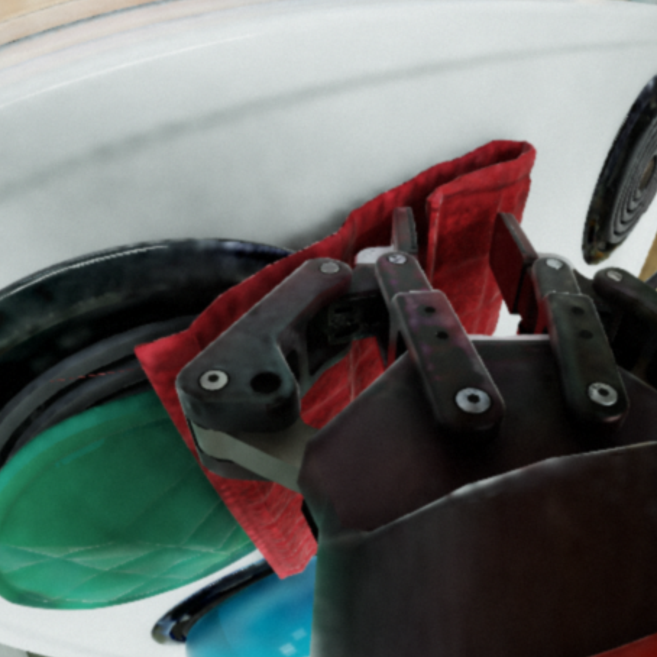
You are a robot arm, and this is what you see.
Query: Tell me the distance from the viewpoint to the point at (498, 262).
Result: About 15.5 cm.
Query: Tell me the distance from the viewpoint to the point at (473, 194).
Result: About 15.8 cm.
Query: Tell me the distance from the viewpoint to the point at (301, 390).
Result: About 11.5 cm.
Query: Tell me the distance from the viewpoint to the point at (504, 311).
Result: About 29.7 cm.
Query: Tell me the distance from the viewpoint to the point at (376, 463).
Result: About 7.4 cm.
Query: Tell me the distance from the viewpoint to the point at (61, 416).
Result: About 12.9 cm.
